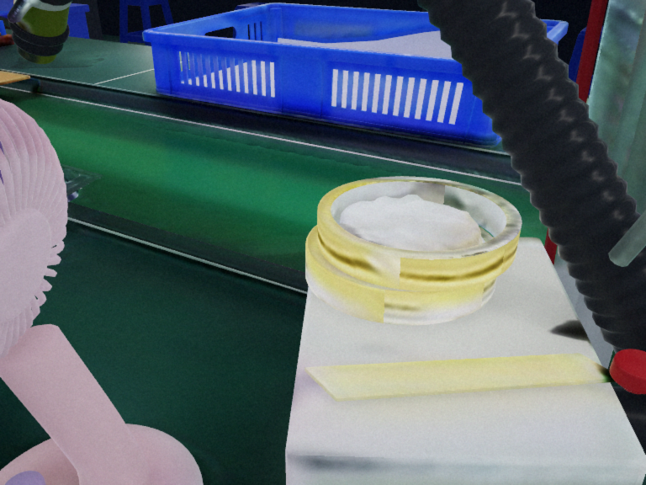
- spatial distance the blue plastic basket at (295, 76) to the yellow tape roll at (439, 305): 642mm
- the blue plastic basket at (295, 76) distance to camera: 843mm
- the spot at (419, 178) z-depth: 329mm
